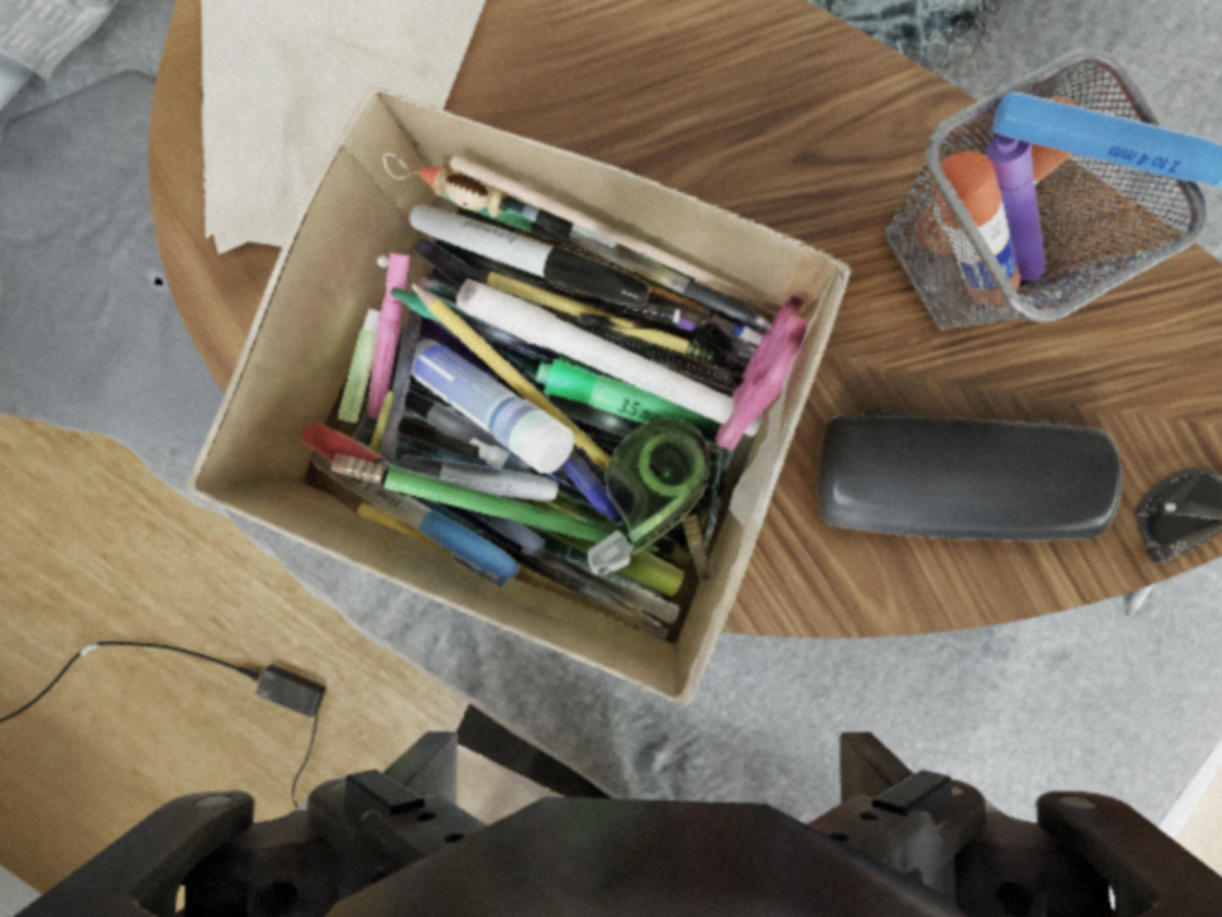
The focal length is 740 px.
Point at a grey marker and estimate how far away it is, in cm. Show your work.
Pixel: (463, 476)
Edge pixels: (442, 471), (556, 492)
Size in the image = √((556 − 442)² + (492 − 471)²) = 116 px
Physical size ≈ 5.4 cm
Depth = focal length × physical size ÷ size in the image = 740 × 5.4 ÷ 116 = 34.4 cm
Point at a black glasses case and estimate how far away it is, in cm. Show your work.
Pixel: (947, 483)
Edge pixels: (815, 469), (1121, 486)
Size in the image = √((1121 − 815)² + (486 − 469)²) = 306 px
Physical size ≈ 15.9 cm
Depth = focal length × physical size ÷ size in the image = 740 × 15.9 ÷ 306 = 38.5 cm
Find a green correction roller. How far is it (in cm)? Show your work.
Pixel: (668, 479)
Edge pixels: (615, 507), (705, 440)
Size in the image = √((705 − 615)² + (507 − 440)²) = 112 px
Physical size ≈ 5.7 cm
Depth = focal length × physical size ÷ size in the image = 740 × 5.7 ÷ 112 = 37.7 cm
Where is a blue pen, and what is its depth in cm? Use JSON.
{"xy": [1165, 150], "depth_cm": 30.5}
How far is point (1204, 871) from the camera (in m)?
0.10
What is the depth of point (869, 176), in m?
0.43
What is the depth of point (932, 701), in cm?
86.3
